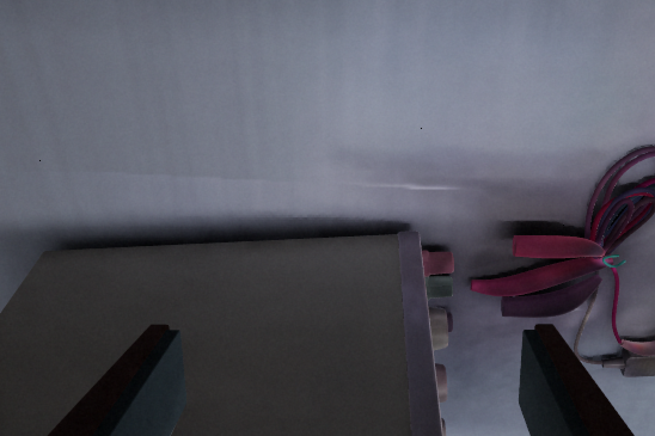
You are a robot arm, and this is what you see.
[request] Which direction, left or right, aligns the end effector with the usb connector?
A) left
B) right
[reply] B
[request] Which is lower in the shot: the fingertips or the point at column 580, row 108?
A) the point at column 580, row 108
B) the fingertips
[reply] B
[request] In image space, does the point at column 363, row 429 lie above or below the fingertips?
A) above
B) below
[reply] B
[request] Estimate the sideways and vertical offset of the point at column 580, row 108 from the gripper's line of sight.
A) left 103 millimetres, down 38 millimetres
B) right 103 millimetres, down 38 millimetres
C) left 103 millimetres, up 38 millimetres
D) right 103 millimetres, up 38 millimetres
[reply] D
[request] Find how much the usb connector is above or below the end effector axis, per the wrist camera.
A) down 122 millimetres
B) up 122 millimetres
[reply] A
